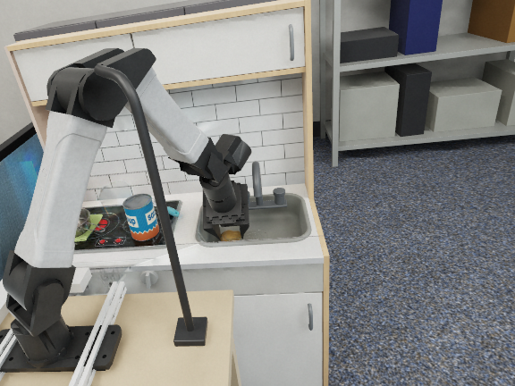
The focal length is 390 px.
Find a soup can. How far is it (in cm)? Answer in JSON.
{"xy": [132, 205], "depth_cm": 83.7}
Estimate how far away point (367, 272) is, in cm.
141.1
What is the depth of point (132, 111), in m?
0.400
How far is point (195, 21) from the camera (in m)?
0.742
